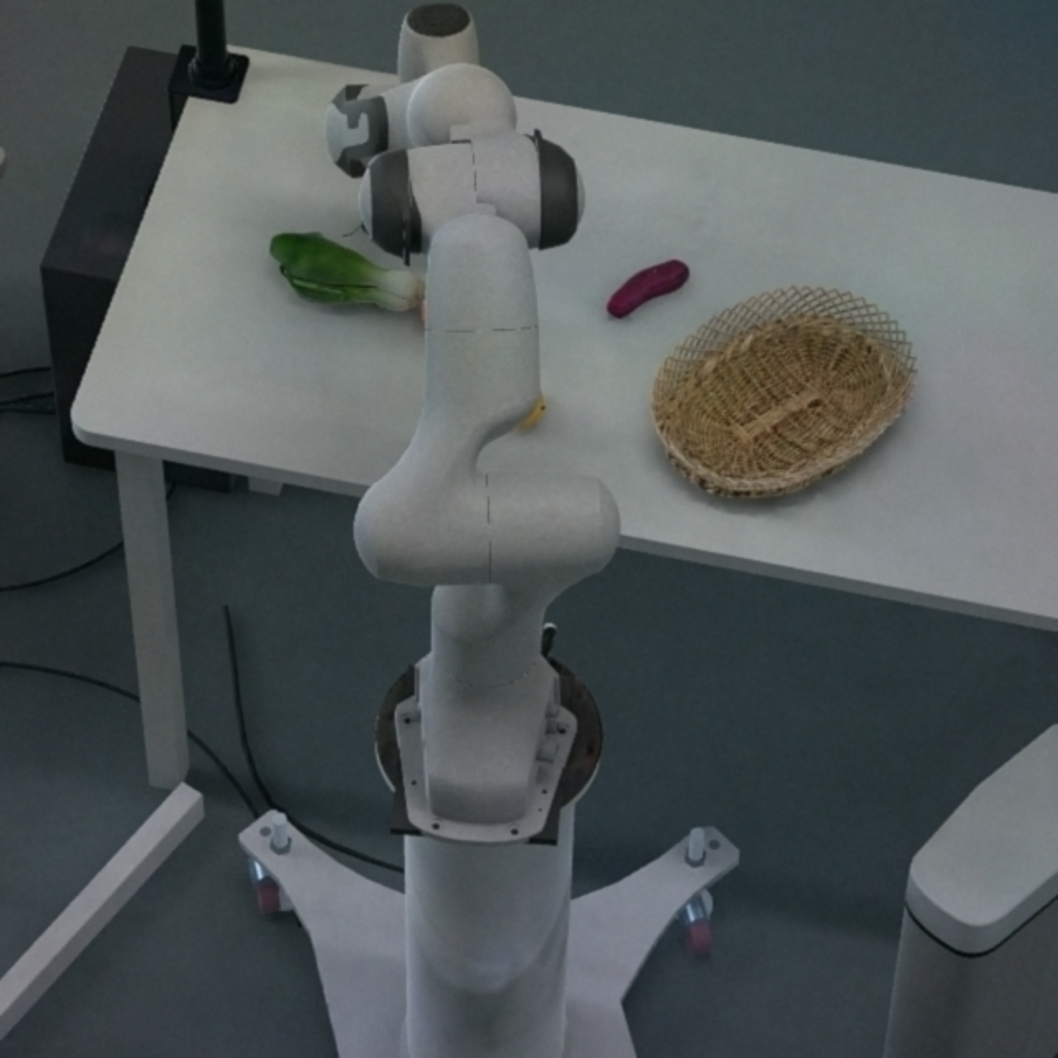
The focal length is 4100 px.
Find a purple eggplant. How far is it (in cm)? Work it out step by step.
Location: (629, 291)
Edge pixels: (606, 307), (687, 265)
Size in pixels = √((687 − 606)² + (307 − 265)²) = 91 px
Real size ≈ 10.8 cm
Distance = focal length × real size ÷ size in pixels = 4100 × 10.8 ÷ 91 = 486.6 cm
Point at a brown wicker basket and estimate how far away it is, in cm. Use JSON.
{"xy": [822, 410], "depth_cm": 449.7}
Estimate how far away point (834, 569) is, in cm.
437.4
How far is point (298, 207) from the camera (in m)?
4.67
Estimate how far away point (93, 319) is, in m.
5.14
